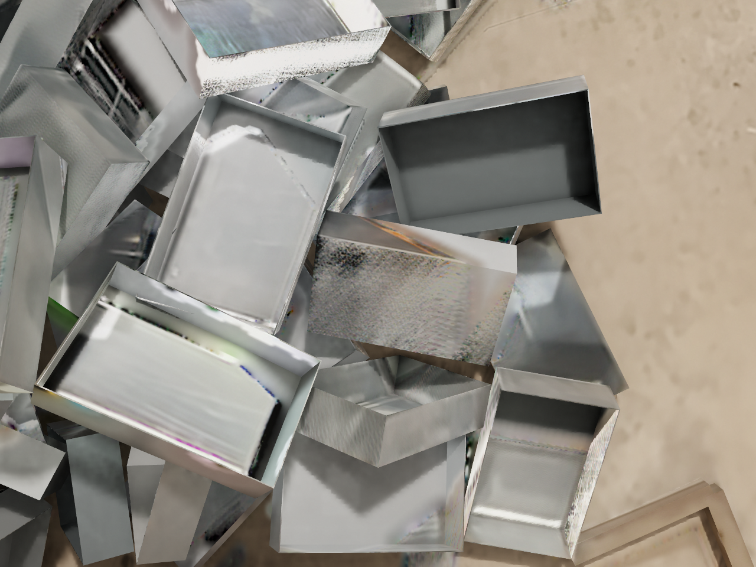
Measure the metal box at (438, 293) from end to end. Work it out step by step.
Real size ≈ 20.0 cm
Edges: (313, 270), (506, 306)
Size in the image = √((506 - 313)² + (306 - 270)²) = 196 px
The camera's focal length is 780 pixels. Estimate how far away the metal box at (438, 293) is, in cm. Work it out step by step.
Depth = focal length · real size / size in the image = 780 · 20.0 / 196 = 79.6 cm
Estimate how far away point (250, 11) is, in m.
0.779
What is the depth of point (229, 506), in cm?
89.2
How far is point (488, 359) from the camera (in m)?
0.838
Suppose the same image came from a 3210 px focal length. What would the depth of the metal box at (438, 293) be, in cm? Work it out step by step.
Depth = focal length · real size / size in the image = 3210 · 20.0 / 196 = 327.6 cm
